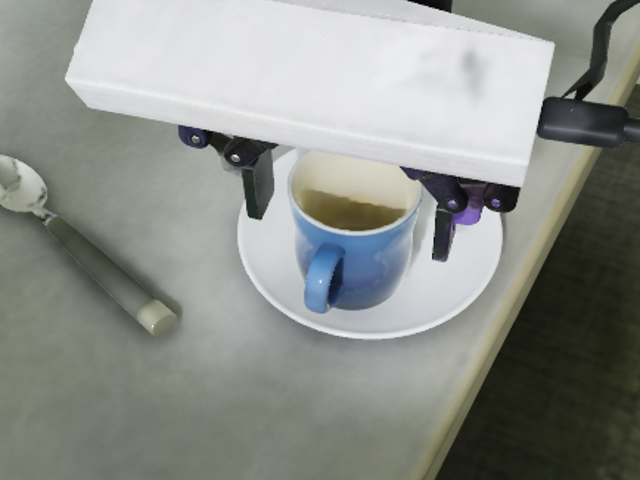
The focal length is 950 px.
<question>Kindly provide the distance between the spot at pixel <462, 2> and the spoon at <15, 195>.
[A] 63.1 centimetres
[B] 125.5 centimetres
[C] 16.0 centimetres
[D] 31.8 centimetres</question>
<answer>D</answer>
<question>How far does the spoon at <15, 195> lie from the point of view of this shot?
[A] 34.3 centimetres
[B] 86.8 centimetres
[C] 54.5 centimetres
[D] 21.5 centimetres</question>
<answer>C</answer>
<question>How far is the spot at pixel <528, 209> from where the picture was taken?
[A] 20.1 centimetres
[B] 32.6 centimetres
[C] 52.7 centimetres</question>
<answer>C</answer>
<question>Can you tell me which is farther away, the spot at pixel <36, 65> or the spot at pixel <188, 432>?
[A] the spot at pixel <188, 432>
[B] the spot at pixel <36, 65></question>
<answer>B</answer>
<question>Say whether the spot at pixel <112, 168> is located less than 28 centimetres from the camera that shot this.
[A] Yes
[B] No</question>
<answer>B</answer>
